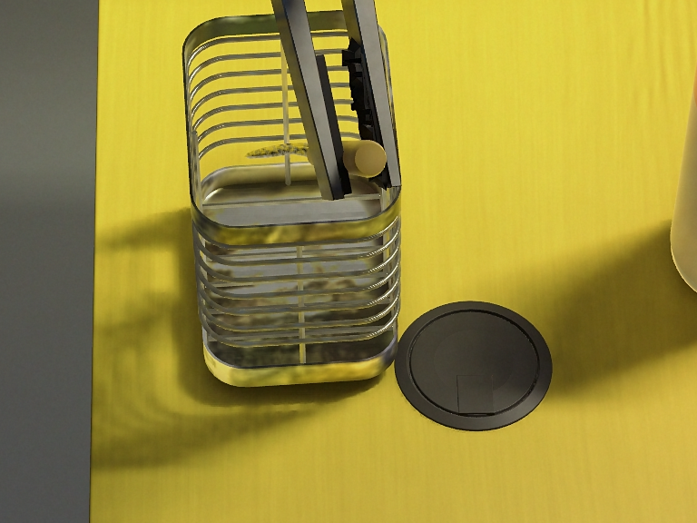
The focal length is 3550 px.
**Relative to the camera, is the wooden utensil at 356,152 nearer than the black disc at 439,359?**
yep

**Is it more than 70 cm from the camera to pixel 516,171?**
yep

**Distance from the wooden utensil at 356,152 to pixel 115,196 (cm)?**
27 cm

